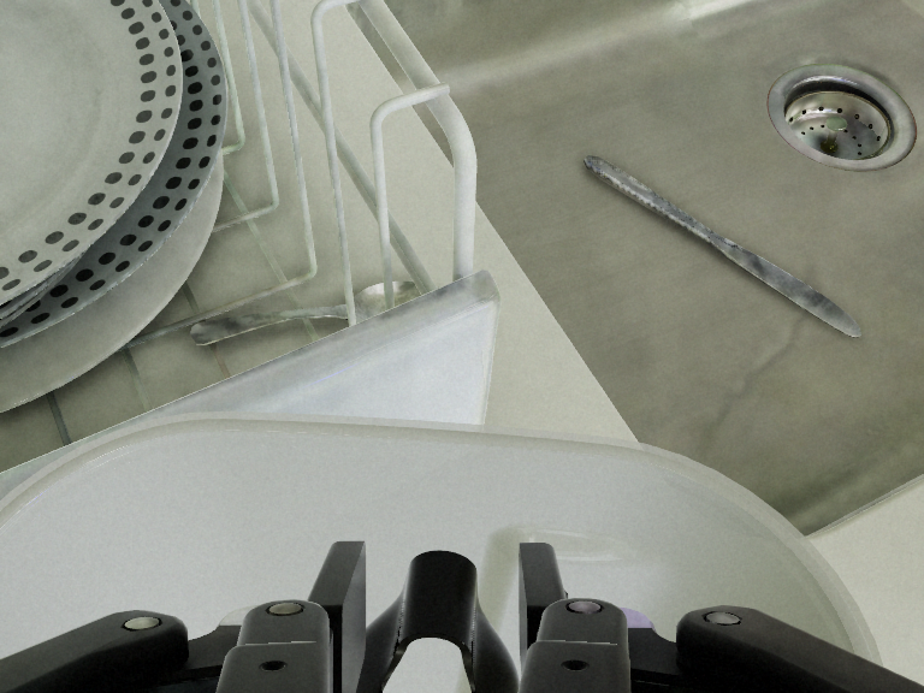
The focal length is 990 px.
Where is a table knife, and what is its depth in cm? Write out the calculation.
Position in the image: (803, 292)
Edge pixels: (585, 156), (861, 332)
Size in pixels = √((861 - 585)² + (332 - 156)²) = 327 px
Real size ≈ 21.8 cm
Depth = focal length · real size / size in pixels = 990 · 21.8 / 327 = 66.0 cm
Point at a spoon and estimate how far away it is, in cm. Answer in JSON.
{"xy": [205, 331], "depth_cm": 42.9}
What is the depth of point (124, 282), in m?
0.435
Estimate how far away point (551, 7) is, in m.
0.704
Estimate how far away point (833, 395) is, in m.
0.607
